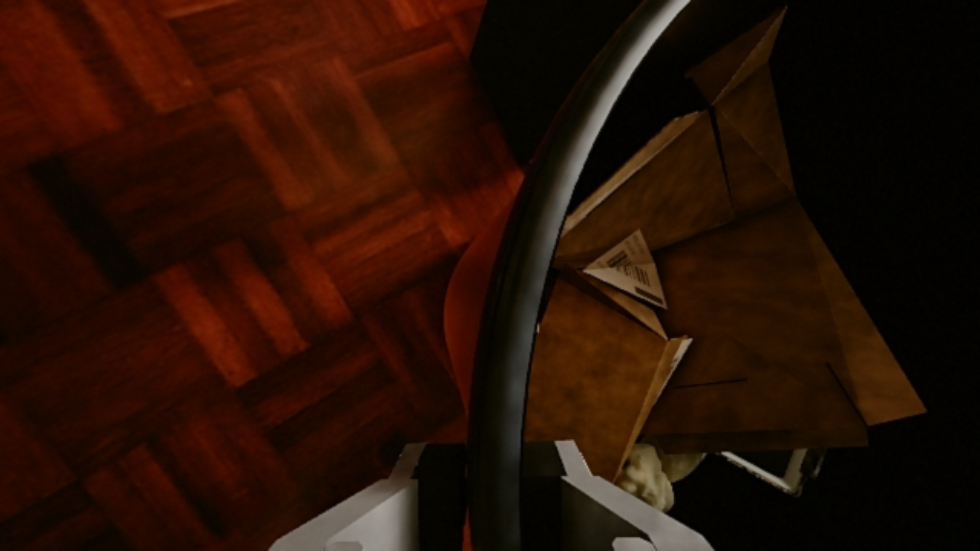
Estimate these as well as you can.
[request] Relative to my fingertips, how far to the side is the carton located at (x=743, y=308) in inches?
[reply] 6.2 inches right
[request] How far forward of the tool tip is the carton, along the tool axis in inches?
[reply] about 4.7 inches
